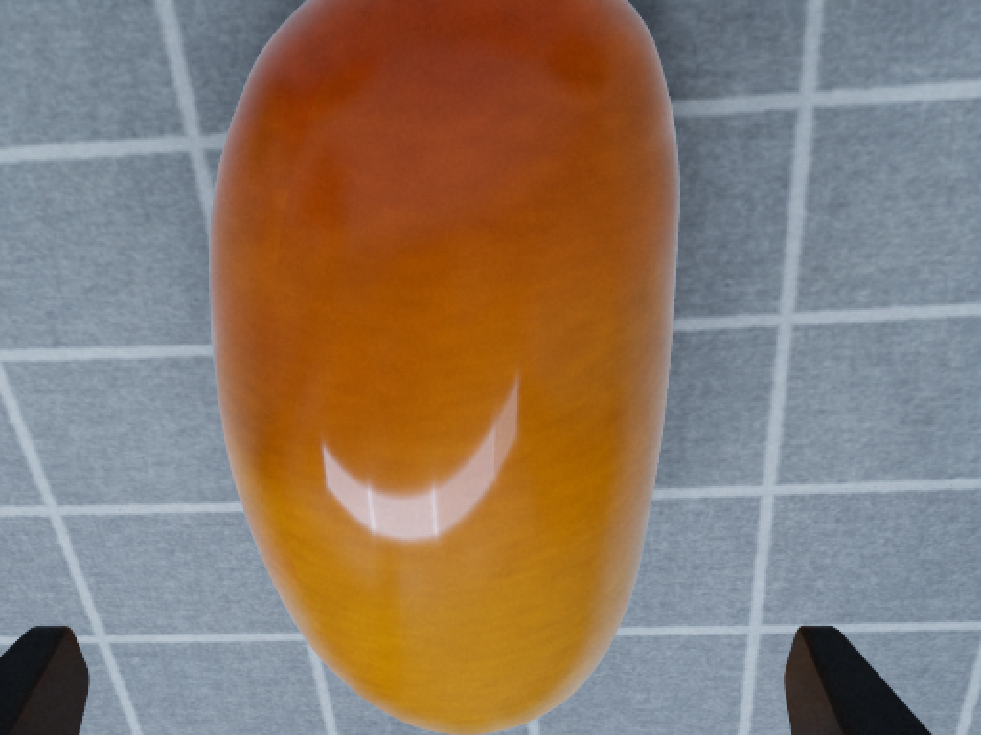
(1) How far to the left or right of where the gripper is pointing is the point at (x=932, y=129)? [cm] Positive means right.
Solution: 7.3
(2) How far to the left or right of where the gripper is pointing is the orange mango? [cm] Use signs: + is right.
Solution: 0.7
(3) How far to the left or right of where the gripper is pointing is the point at (x=583, y=456)? [cm] Count right as positive.
Solution: 1.7
(4) How far to the left or right of where the gripper is pointing is the point at (x=123, y=232)? [cm] Use signs: + is right.
Solution: -5.5
(5) What is the forward (approach-axis) distance from the jaw tips to the orange mango? [cm]
Solution: 1.3
